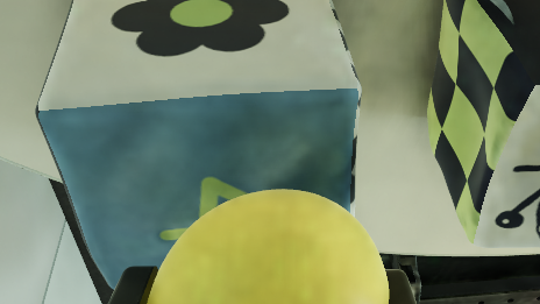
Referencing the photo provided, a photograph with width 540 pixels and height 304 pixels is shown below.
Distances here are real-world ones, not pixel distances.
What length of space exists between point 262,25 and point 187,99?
3.4cm

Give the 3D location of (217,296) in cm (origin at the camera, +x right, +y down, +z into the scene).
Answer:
(-0.9, 2.4, 9.2)

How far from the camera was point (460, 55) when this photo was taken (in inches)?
7.11

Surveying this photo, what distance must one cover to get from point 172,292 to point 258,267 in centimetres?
1.7

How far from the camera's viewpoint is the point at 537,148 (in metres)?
0.151

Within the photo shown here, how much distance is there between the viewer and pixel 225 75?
0.428ft

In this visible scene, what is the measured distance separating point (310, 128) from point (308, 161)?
0.011 meters

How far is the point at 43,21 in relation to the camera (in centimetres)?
19.7

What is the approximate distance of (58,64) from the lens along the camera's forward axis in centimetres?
13.7

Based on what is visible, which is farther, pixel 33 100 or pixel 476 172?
pixel 33 100

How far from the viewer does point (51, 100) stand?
0.127m

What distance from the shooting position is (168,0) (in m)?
0.158

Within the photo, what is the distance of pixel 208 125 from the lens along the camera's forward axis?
0.431 ft

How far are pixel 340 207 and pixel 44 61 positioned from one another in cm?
14.4

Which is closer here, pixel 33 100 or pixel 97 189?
pixel 97 189

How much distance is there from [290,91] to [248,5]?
0.041 m

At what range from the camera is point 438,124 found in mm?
214

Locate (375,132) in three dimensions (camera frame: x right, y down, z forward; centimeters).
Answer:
(4.7, -0.9, 24.3)

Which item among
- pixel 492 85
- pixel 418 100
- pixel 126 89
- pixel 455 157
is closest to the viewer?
pixel 126 89

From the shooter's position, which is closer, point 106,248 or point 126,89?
point 126,89

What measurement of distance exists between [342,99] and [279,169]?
0.086 feet

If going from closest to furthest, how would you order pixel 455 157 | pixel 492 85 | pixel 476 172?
pixel 492 85 < pixel 476 172 < pixel 455 157

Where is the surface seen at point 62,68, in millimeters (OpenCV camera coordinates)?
(-51, -21, 136)
